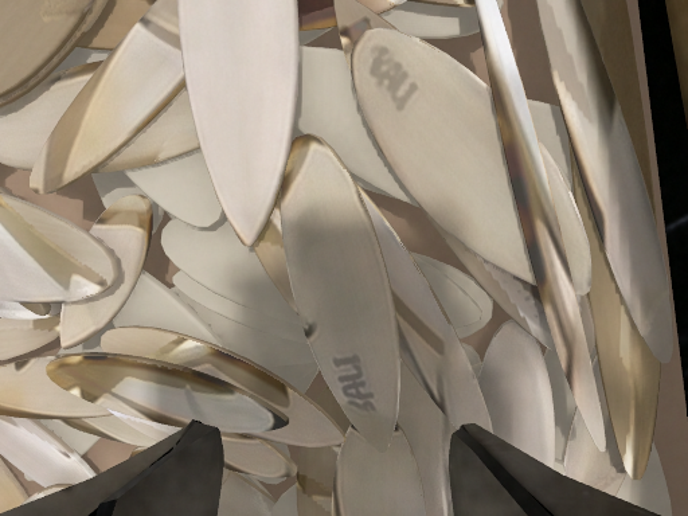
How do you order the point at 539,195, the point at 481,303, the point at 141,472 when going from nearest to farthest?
the point at 141,472 < the point at 539,195 < the point at 481,303

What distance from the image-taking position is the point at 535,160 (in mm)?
155

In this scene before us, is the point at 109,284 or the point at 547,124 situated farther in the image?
the point at 109,284

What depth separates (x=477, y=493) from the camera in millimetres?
98

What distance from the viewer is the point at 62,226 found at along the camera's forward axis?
7.45 inches

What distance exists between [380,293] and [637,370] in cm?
7.1

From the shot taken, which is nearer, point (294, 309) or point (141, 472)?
point (141, 472)

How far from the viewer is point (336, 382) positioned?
18.0 cm

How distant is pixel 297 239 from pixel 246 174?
0.022 m

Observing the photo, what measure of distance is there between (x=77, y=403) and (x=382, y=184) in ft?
0.455

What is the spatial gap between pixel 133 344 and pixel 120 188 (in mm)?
48

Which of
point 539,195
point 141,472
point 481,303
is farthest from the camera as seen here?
point 481,303

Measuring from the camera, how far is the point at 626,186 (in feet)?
0.527

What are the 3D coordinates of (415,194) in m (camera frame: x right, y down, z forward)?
(0.019, -0.016, 0.168)

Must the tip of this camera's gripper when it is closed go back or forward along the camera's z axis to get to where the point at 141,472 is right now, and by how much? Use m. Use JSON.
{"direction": "back", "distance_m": 0.033}

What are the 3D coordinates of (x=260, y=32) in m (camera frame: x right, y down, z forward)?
(-0.021, -0.055, 0.159)

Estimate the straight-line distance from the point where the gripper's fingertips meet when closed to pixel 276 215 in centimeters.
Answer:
7.4

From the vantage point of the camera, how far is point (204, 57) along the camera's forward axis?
16.2 cm

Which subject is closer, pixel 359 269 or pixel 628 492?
pixel 359 269

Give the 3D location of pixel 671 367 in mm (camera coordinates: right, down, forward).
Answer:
(94, 31, 187)

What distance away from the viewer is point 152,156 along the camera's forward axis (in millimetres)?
178

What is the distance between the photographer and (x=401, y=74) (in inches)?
6.40

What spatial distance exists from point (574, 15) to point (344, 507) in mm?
148

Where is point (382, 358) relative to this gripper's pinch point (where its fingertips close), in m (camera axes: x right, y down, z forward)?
(0.013, -0.003, 0.054)

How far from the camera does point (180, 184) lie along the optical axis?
7.13 inches

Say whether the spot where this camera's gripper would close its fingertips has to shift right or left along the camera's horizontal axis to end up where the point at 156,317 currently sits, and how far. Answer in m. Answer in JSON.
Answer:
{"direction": "left", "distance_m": 0.056}

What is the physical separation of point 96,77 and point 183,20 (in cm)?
3.1
